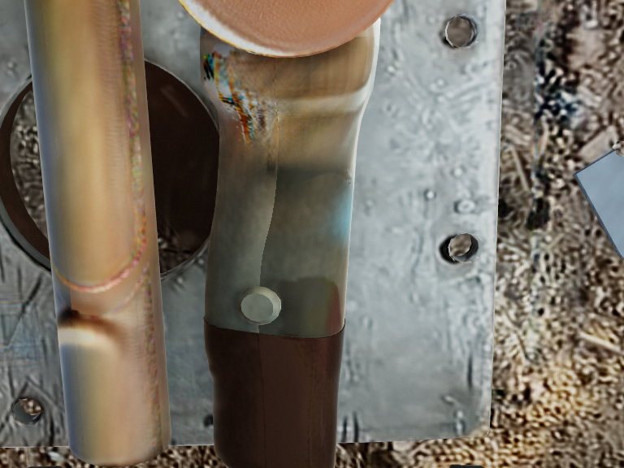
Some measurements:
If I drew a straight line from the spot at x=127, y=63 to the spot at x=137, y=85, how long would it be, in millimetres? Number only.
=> 11
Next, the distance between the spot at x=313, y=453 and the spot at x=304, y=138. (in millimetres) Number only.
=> 136
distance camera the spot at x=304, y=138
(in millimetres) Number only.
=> 276
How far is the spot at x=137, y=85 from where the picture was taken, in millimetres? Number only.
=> 305
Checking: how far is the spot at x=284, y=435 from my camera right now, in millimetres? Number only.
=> 304
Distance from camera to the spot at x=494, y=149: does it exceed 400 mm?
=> No.
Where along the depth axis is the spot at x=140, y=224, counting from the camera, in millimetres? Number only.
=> 312
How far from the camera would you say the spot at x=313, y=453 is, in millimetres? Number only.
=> 309
